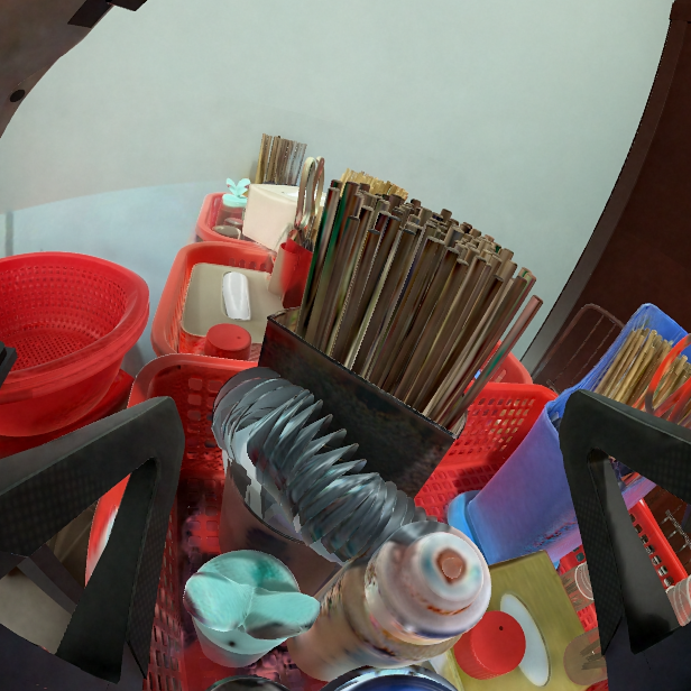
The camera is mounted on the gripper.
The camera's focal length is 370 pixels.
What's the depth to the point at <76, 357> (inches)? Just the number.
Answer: 15.2
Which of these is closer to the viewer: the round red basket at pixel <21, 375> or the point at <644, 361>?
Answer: point at <644, 361>
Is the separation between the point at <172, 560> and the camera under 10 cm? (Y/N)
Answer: N.
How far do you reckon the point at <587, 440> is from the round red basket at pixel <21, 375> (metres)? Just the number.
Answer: 0.515
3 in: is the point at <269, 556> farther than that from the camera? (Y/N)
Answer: Y.
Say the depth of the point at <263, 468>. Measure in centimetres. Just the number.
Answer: 15.5
